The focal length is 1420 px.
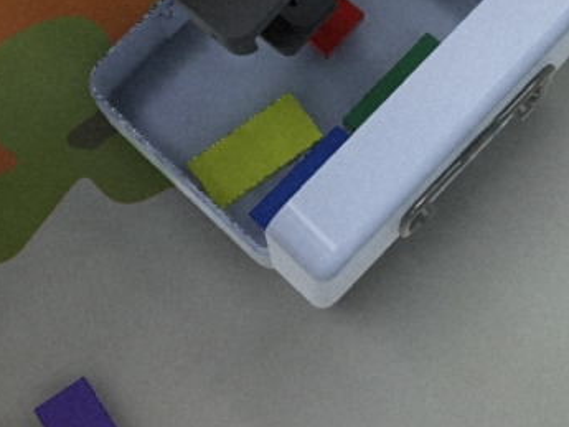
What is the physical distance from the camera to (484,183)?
19.84 inches

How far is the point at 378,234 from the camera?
38.8 cm

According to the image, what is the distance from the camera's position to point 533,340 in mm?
493

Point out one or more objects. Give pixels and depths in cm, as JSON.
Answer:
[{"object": "yellow domino", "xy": [244, 172], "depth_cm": 49.7}]

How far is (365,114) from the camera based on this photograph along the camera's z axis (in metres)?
0.499

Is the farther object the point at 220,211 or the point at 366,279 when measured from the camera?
the point at 366,279

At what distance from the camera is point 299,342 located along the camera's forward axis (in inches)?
19.56

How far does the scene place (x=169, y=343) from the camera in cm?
49.9

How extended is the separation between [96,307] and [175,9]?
0.108 meters

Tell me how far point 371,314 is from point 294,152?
63 mm

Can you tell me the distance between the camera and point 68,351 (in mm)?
500

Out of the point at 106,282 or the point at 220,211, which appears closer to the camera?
the point at 220,211

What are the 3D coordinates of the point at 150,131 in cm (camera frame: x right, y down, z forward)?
(-4.8, -3.0, 50.9)

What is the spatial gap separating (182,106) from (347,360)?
4.25 inches

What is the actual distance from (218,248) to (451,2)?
12.2 cm

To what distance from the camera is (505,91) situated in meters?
0.380

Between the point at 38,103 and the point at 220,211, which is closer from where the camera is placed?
the point at 220,211

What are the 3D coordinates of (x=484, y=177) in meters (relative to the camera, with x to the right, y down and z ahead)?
(0.071, -0.013, 0.504)
